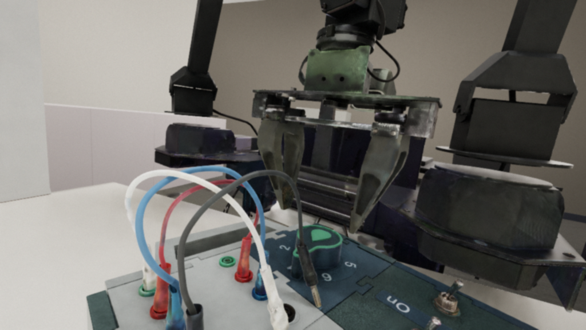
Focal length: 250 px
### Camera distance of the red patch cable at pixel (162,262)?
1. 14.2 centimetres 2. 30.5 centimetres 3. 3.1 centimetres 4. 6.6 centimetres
1.

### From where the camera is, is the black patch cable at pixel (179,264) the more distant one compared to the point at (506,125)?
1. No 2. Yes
1.

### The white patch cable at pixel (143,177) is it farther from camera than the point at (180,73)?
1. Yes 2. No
2.

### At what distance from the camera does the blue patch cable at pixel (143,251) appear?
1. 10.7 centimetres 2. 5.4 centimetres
1.

